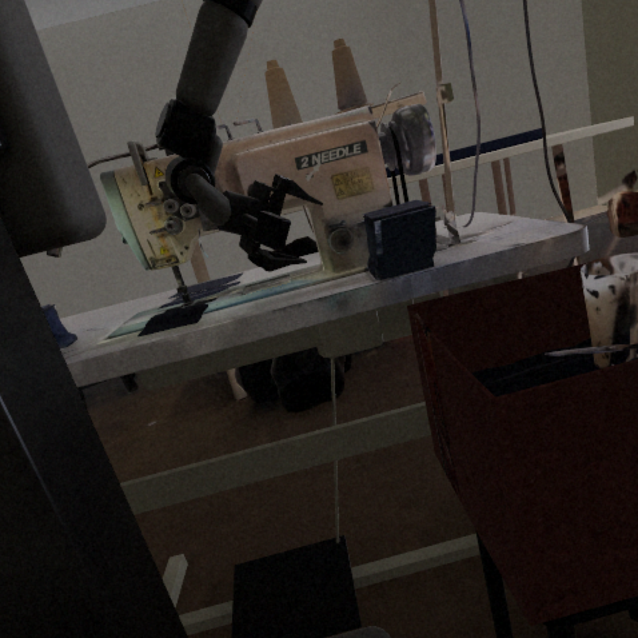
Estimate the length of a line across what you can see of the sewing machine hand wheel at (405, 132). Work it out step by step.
Physical size ≈ 10.7 cm
Edge pixels: (401, 108), (414, 174)
Apparent size = √((414 − 401)² + (174 − 108)²) = 67 px
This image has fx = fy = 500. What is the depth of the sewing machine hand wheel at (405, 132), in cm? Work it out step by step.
Distance = focal length × physical size / apparent size = 500 × 10.7 / 67 = 79.9 cm
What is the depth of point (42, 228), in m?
0.421
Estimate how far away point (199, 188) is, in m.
0.652
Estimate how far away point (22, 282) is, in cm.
38.3
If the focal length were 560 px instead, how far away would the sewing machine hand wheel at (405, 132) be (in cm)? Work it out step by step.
Distance = focal length × physical size / apparent size = 560 × 10.7 / 67 = 89.4 cm
